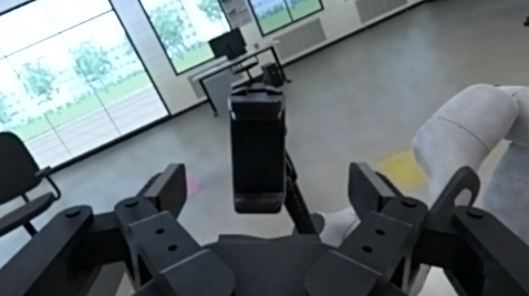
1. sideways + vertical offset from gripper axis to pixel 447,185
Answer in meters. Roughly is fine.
The alignment correction needed for pixel 447,185 in the end effector's frame is 0.29 m to the right and 0.14 m down.
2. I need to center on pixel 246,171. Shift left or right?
Pixel 246,171 lies to the gripper's left.
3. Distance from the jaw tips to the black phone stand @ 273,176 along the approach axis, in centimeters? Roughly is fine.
Only counting the approach direction, the black phone stand @ 273,176 is forward of the fingertip plane by 4 cm.
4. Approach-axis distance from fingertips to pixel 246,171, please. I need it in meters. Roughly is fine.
Projected onto the approach axis, the distance from the fingertips to pixel 246,171 comes to 0.04 m.
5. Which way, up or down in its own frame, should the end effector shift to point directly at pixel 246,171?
To aim directly at pixel 246,171, the end effector must shift, in its own frame, down.
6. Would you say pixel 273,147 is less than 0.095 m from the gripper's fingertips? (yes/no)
Yes
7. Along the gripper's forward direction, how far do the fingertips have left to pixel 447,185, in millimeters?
Along the gripper's pointing direction, pixel 447,185 lies ahead of the fingertips by 281 mm.
